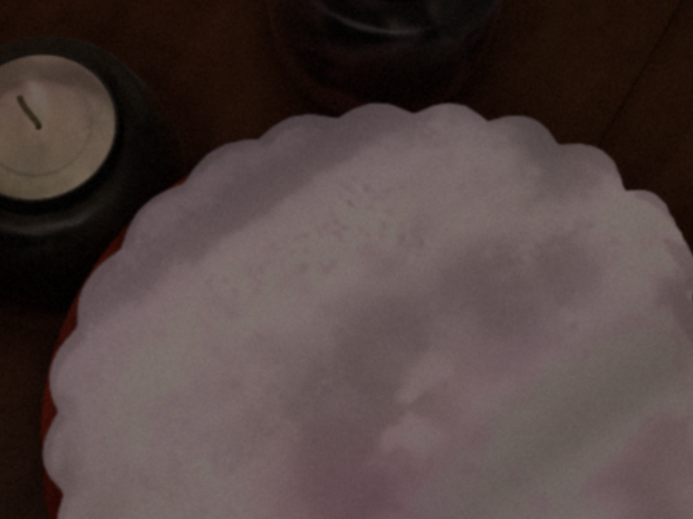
> Estimate the distance from the camera to the tea light near (51, 128). I need it in m.
0.376
> Checking: how far is the surface at (672, 190) from the surface at (511, 284) (m)?
0.107
> Compare the depth of the surface at (511, 284) and the surface at (514, 31); which is closer to the camera?
surface at (511, 284)
> Find the depth of the surface at (153, 346). I need it in m.
0.347
> Range to the surface at (480, 218) (m)?
0.365
> How much distance separates the camera from the surface at (297, 192) (m)?
0.364
> What depth would a depth sensor at the camera report for the surface at (672, 190) (m)?
0.447
